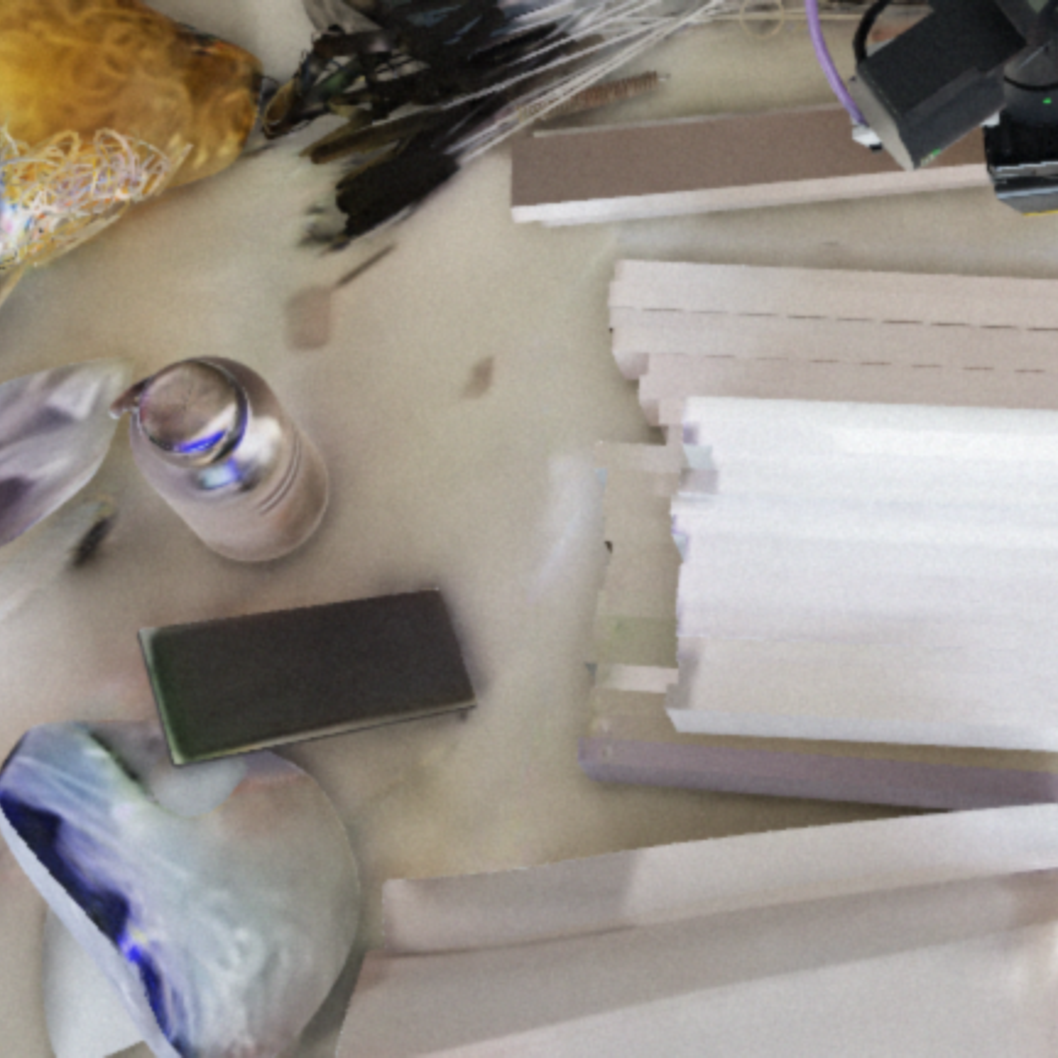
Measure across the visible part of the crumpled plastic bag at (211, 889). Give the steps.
True size: about 16.8 cm
Edges: (37, 889), (360, 889)
Apparent size = 360 - 37 = 323 px
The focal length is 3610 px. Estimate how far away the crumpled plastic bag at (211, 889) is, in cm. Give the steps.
Depth = focal length * true size / apparent size = 3610 * 16.8 / 323 = 187.8 cm
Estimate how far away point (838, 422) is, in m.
1.87
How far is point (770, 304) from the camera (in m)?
1.94
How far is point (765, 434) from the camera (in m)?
1.87
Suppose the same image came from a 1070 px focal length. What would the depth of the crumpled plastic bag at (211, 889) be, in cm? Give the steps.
Depth = focal length * true size / apparent size = 1070 * 16.8 / 323 = 55.7 cm
